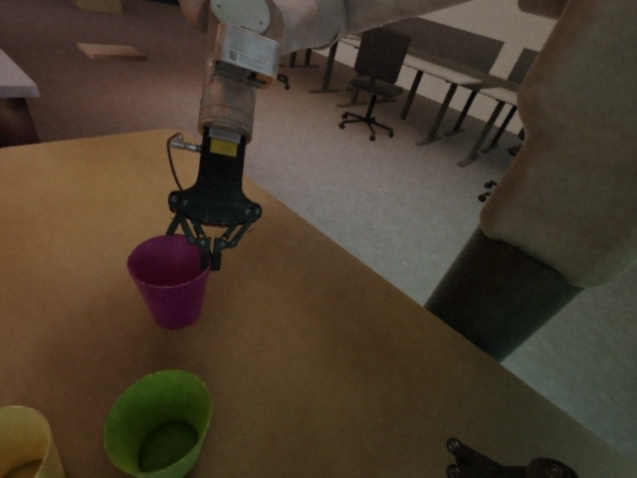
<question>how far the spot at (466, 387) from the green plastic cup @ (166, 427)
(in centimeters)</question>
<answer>36 cm</answer>
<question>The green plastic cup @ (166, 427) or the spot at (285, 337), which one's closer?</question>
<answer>the green plastic cup @ (166, 427)</answer>
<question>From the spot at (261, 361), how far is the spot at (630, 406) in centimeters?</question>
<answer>183 cm</answer>
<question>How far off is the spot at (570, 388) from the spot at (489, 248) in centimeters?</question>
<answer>139 cm</answer>
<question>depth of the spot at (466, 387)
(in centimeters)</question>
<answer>41 cm</answer>
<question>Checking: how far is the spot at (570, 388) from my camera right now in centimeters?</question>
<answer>135 cm</answer>
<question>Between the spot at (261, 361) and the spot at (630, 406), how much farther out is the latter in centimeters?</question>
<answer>97 cm</answer>
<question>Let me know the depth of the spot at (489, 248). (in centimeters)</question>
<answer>46 cm</answer>
